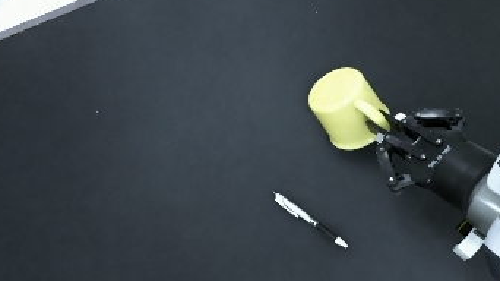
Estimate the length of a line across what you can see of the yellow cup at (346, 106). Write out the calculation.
True size ≈ 12.0 cm
Edge pixels: (326, 74), (371, 143)
Apparent size = √((371 − 326)² + (143 − 74)²) = 82 px
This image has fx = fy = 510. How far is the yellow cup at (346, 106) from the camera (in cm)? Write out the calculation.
Distance from the camera = focal length × true size / apparent size = 510 × 12.0 / 82 = 74.6 cm
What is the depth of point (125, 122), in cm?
89.5
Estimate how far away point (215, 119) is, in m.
0.861
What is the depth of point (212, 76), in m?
0.884
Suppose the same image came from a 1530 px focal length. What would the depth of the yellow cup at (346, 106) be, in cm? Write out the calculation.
Distance from the camera = focal length × true size / apparent size = 1530 × 12.0 / 82 = 223.9 cm
